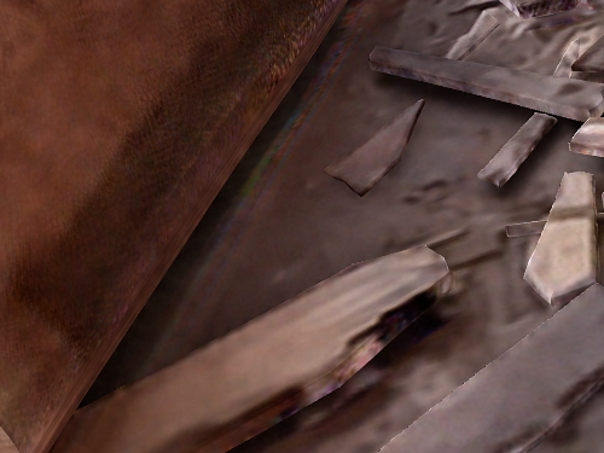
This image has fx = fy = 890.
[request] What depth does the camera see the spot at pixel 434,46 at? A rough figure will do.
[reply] 36 centimetres.
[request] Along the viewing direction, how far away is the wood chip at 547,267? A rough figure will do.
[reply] 25 centimetres.
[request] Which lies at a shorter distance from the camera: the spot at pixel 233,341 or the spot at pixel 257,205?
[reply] The spot at pixel 233,341.
